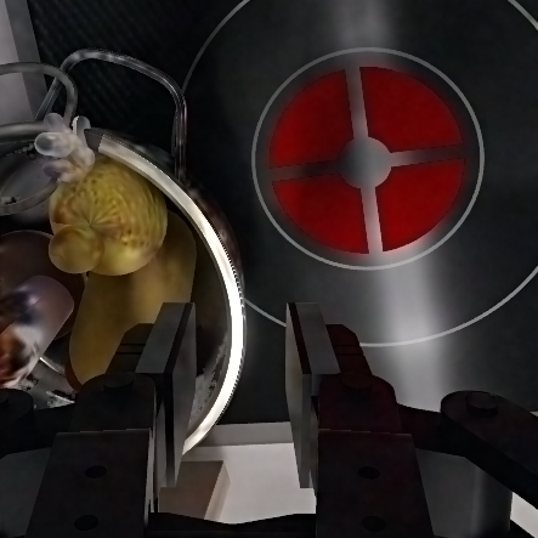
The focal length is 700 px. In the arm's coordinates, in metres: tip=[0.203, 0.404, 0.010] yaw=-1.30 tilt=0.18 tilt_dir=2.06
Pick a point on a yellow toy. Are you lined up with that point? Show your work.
Yellow toy: at (115, 230)
Where the gripper would land: (274, 273)
Offset right in the image ~ -0.031 m
Offset up in the image ~ 0.023 m
Image right, in the arm's axes = (cos(yaw), sin(yaw)) = (cos(-1.30), sin(-1.30)) = (0.267, -0.964)
Image up, in the arm's axes = (-sin(yaw), cos(yaw)) = (0.964, 0.267)
Move = offset right * image right + offset up * image up = -0.031 * (0.267, -0.964) + 0.023 * (0.964, 0.267) = (0.014, 0.036) m
Goal = tip + move = (0.203, 0.404) + (0.014, 0.036) = (0.217, 0.440) m
Distance to move = sqrt(0.014**2 + 0.036**2) = 0.039 m
Lined up (within 0.02 m)? 0.039 >= 0.02, so no
